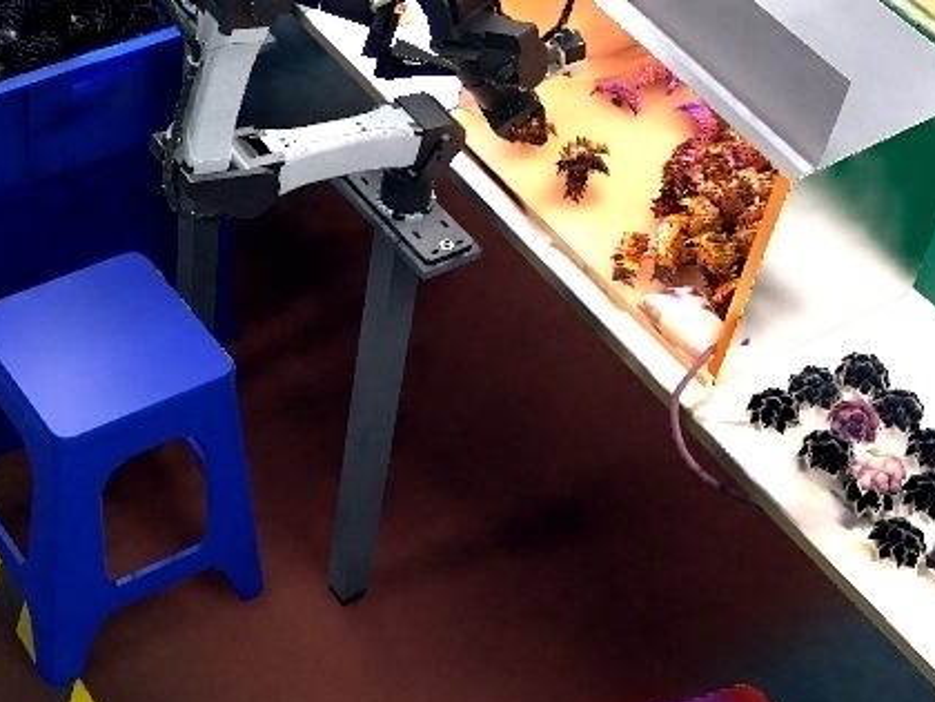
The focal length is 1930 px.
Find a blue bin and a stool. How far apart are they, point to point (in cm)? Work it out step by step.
Blue bin: pixel (136, 74), depth ≈ 275.6 cm
Stool: pixel (103, 364), depth ≈ 255.6 cm
Gap across the image ≈ 42.3 cm
Depth gap = 275.6 - 255.6 = 20.0 cm
Distance = √(gap across the image² + depth gap²) = √(42.3² + 20.0²) = 46.8 cm
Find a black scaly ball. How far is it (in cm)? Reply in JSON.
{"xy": [907, 417], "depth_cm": 212.7}
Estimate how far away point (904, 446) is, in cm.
212.9
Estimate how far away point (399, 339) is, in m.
2.479
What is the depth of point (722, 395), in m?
2.168
